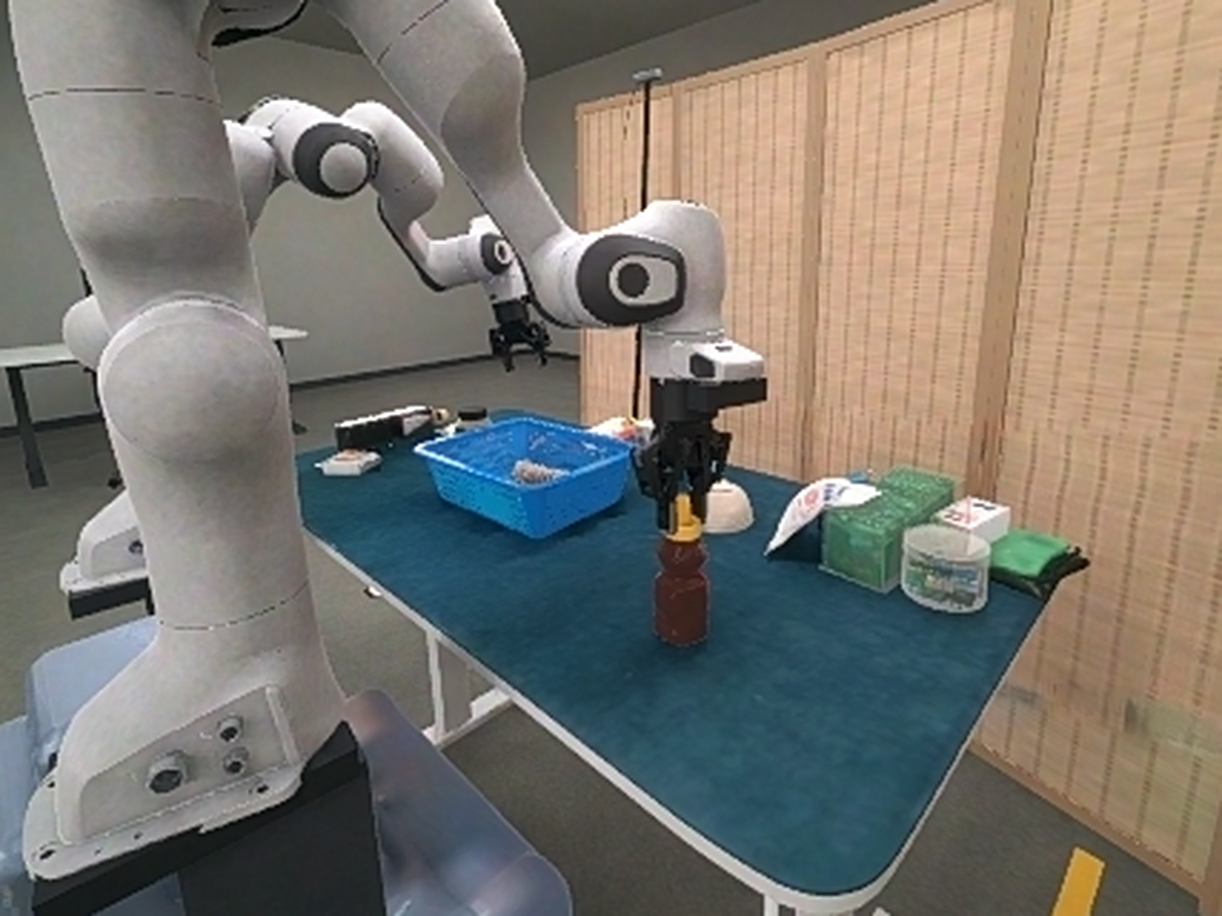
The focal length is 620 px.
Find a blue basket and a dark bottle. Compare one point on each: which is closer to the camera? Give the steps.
Blue basket: at (459, 488), depth: about 107.1 cm
Dark bottle: at (367, 430), depth: about 142.8 cm
Depths: 107.1 < 142.8
Closer to the camera: blue basket
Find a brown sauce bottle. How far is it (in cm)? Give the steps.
Pixel: (673, 585)
Edge pixels: (681, 541), (681, 646)
Apparent size = 646 - 541 = 105 px
Actual size: about 11.6 cm
Depth = focal length * actual size / apparent size = 620 * 11.6 / 105 = 68.5 cm
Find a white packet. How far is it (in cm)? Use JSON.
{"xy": [839, 490], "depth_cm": 86.1}
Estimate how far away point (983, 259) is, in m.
1.362
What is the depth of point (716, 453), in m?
0.711
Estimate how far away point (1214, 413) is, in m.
1.055
